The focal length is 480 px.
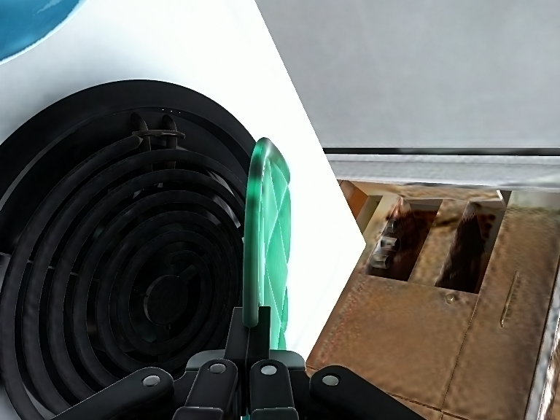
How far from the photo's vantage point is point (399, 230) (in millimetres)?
2078

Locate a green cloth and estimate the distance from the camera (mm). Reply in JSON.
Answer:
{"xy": [271, 204], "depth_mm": 245}

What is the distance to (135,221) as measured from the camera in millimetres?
312

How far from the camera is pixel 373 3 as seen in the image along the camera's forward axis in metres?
0.531

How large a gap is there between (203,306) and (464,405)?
1.264 meters

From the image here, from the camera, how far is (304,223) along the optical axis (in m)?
0.409

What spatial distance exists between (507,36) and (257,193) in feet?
1.370

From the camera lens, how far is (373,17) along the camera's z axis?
21.43 inches

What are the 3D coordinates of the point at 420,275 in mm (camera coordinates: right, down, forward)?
(503, 234, 1723)

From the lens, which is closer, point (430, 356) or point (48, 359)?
point (48, 359)

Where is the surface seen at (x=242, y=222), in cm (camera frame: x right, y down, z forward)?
(-2.6, 0.9, 33.6)

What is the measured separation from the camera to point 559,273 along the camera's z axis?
146.0cm

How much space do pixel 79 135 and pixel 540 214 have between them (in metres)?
1.746

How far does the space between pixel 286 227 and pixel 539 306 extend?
1.433 metres

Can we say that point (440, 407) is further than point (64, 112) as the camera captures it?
Yes

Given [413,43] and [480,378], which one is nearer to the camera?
[413,43]

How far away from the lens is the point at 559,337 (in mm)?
1385

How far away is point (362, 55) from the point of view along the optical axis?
0.589 meters
